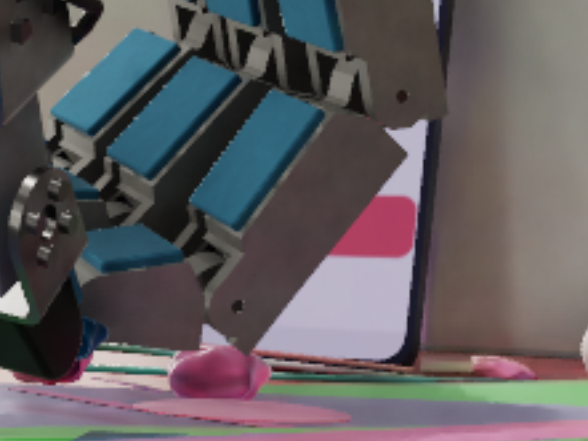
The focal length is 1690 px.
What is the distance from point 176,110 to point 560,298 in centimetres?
15.2

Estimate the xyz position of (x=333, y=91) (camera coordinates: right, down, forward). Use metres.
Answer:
(0.009, -0.028, 0.370)

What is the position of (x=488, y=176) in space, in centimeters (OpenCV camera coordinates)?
(5.6, -1.3, 49.1)

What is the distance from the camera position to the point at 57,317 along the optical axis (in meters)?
0.306

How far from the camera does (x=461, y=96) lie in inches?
19.45

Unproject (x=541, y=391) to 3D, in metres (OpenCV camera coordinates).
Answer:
(0.059, 0.041, 0.404)

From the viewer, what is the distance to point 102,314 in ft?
1.118

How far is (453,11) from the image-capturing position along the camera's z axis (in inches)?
19.49

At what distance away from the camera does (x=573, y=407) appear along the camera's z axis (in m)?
0.381

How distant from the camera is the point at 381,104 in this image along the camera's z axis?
359mm

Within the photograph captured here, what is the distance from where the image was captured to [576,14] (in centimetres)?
48.3

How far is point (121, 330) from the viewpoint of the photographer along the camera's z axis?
13.54 inches

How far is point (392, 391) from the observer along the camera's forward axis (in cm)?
40.7
